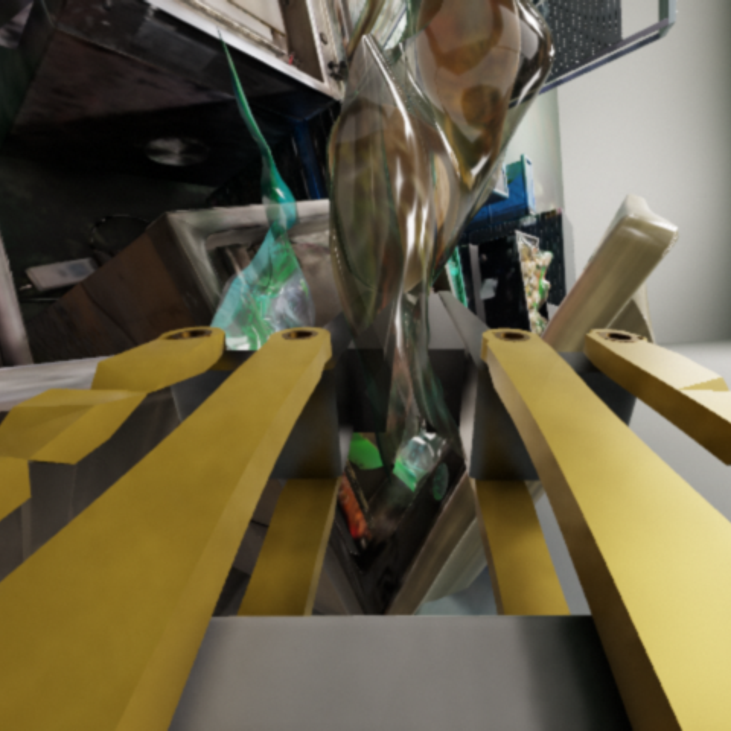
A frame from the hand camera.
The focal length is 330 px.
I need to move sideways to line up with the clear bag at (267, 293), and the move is 0.14m to the left.
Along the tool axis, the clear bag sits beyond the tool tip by 0.21m.
